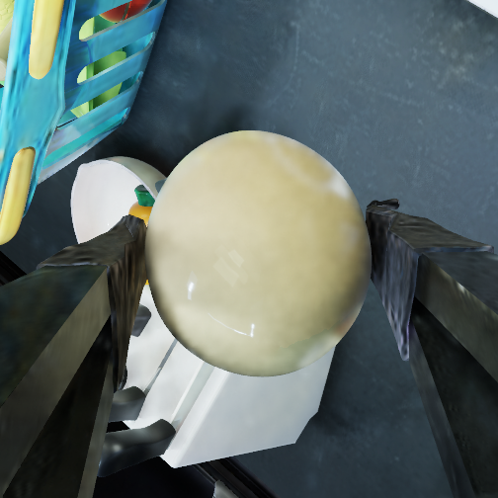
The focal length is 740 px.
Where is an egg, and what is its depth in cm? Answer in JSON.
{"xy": [243, 255], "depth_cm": 11.8}
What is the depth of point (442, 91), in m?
0.350
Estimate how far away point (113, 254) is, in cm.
12.4
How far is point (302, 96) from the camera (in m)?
0.407
